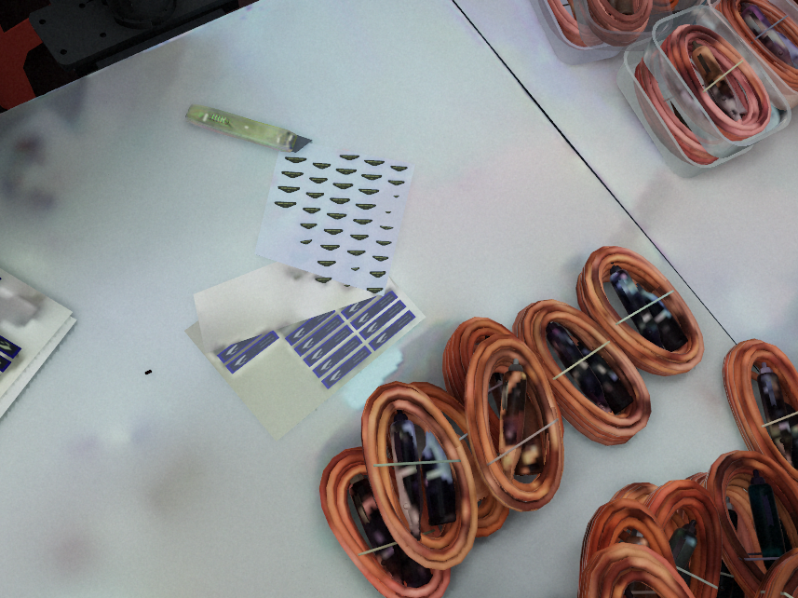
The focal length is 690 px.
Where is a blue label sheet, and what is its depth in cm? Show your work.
Position in the image: (242, 323)
Edges: (258, 268), (351, 379)
Span in pixels = √((351 - 258)² + (379 - 268)²) = 145 px
Actual span ≈ 13.5 cm
Depth = focal length × actual span / span in pixels = 690 × 13.5 / 145 = 64.2 cm
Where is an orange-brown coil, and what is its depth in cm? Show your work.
Position in the image: (660, 349)
Edges: (588, 257), (693, 366)
Span in pixels = √((693 - 588)² + (366 - 257)²) = 151 px
Actual span ≈ 14.3 cm
Depth = focal length × actual span / span in pixels = 690 × 14.3 / 151 = 65.3 cm
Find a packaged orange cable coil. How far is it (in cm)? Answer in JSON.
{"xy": [758, 19], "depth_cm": 76.6}
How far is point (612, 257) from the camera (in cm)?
67.3
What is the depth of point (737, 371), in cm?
66.3
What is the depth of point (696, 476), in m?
0.640
